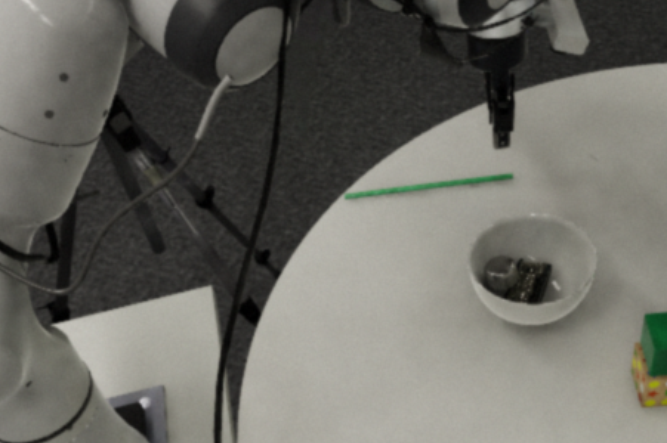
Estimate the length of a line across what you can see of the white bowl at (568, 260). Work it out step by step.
Physical size ~ 14.8 cm
Opposite edges: (469, 268), (596, 268)
Size in pixels = 596 - 469 = 127 px
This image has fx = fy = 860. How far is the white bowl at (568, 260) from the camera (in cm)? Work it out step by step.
Distance from the camera = focal length * physical size / size in pixels = 860 * 14.8 / 127 = 100.2 cm
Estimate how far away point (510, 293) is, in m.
1.078
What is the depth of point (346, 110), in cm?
264.9
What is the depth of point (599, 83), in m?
1.379
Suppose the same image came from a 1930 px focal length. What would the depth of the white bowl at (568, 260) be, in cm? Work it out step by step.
Distance from the camera = focal length * physical size / size in pixels = 1930 * 14.8 / 127 = 224.9 cm
